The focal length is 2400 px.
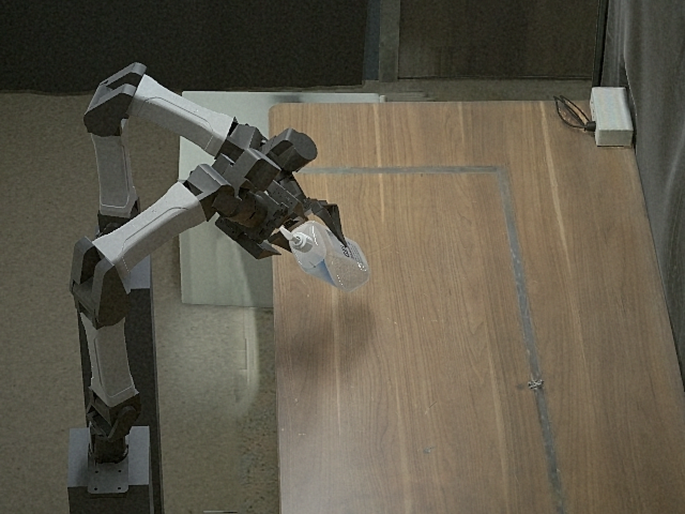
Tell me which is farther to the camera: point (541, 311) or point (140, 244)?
point (541, 311)

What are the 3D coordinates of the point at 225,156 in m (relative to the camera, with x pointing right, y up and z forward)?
(-0.200, 0.171, 4.093)

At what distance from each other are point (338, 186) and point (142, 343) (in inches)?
19.74

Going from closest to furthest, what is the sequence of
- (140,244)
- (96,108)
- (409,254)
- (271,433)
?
(140,244) < (96,108) < (409,254) < (271,433)

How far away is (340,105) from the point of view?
493.2cm

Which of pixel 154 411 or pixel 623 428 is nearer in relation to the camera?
pixel 623 428

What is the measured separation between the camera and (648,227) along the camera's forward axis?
466.3 centimetres

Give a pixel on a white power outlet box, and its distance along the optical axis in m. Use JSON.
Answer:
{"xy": [611, 120], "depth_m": 4.834}

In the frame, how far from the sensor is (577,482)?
416.1 centimetres

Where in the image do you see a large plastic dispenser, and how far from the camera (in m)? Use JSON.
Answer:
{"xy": [345, 272], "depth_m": 4.313}

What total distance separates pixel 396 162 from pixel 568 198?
1.163ft

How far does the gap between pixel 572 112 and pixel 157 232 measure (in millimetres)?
1292

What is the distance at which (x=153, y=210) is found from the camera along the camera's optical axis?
12.844ft

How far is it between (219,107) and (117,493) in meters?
1.843

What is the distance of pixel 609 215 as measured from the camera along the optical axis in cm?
468.7

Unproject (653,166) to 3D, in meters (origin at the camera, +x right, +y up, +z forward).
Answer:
(0.598, 0.174, 4.605)

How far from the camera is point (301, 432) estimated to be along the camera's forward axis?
4.241m

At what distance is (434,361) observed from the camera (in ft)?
14.364

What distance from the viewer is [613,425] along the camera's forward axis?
4.264 metres
